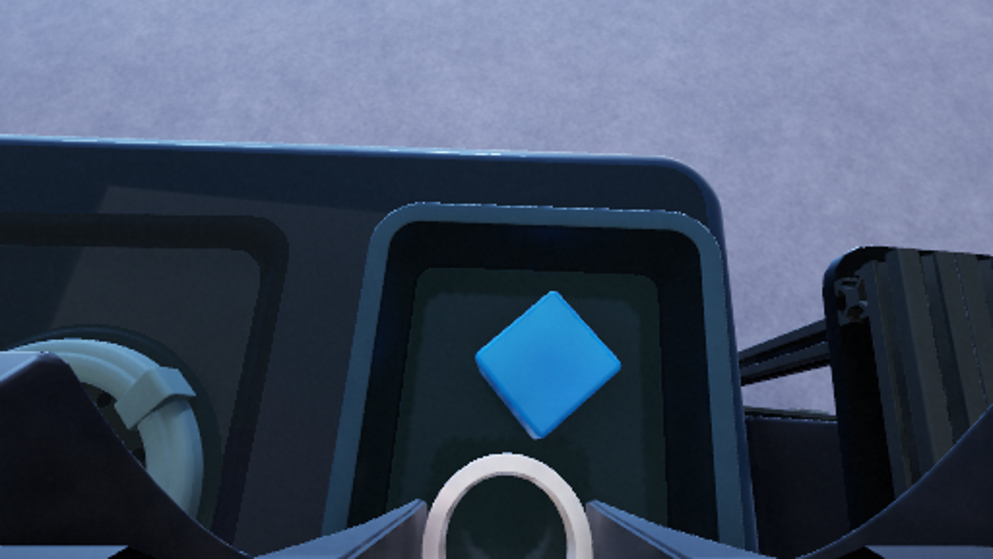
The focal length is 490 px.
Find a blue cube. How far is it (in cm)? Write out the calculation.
Pixel: (516, 361)
Edge pixels: (503, 401), (589, 326)
Apparent size = sqrt((589 - 503)^2 + (401 - 326)^2) = 114 px
Real size ≈ 3.2 cm
Distance = focal length * real size / apparent size = 490 * 3.2 / 114 = 13.8 cm
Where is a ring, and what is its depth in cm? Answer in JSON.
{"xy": [435, 519], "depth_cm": 11.7}
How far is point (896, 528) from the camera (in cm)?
3.3
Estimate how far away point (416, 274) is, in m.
0.176
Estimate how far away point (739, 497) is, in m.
0.121
